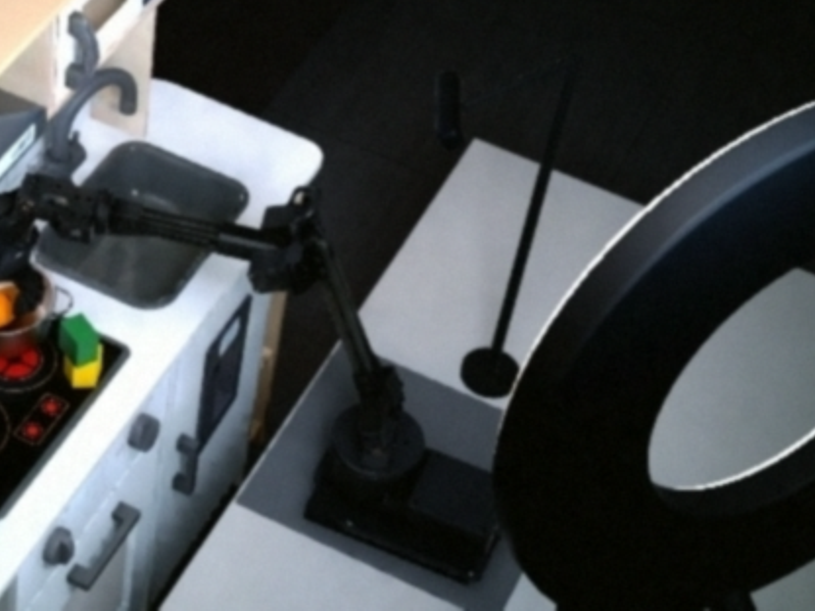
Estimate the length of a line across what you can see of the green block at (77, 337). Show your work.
True size ≈ 5.1 cm
Opposite edges: (68, 319), (90, 362)
Size in pixels = √((90 − 68)² + (362 − 319)²) = 48 px
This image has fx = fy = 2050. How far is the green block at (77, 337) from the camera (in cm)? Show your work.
Depth = focal length × true size / size in pixels = 2050 × 5.1 / 48 = 217.8 cm
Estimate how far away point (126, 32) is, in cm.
219.2
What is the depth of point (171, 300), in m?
2.284
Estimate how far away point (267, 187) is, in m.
2.435
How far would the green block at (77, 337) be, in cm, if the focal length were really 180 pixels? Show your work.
Depth = focal length × true size / size in pixels = 180 × 5.1 / 48 = 19.1 cm
